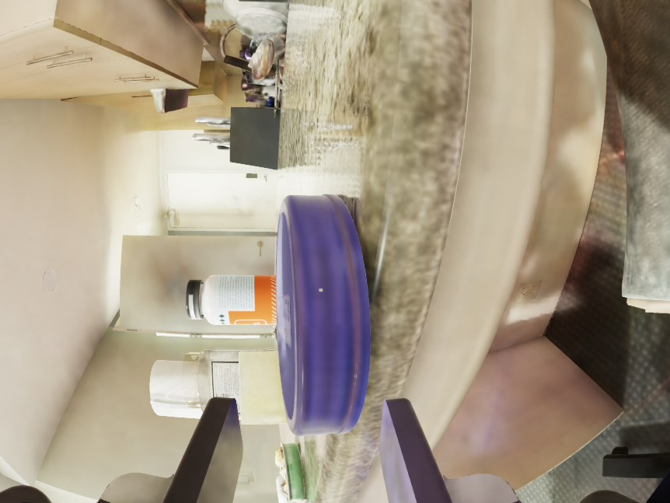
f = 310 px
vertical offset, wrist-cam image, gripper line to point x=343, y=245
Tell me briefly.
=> 42 millimetres up.
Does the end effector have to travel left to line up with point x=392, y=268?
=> no
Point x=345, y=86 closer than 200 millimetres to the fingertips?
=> yes
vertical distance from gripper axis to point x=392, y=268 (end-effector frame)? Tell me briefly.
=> Target offset 34 millimetres up.
